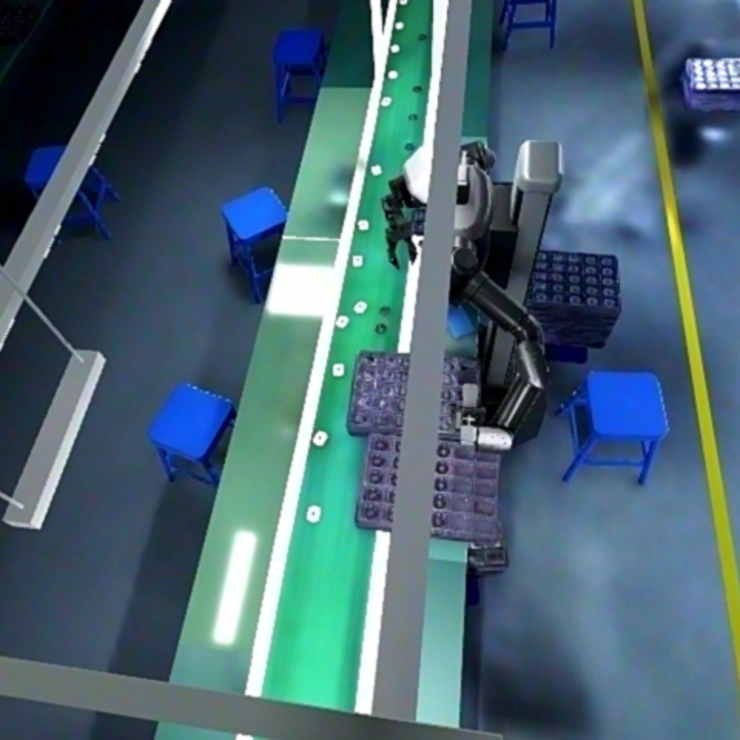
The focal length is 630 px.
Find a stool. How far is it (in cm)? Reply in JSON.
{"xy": [631, 420], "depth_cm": 241.4}
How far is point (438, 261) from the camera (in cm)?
123.6
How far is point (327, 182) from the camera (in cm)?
280.4
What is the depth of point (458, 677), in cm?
176.2
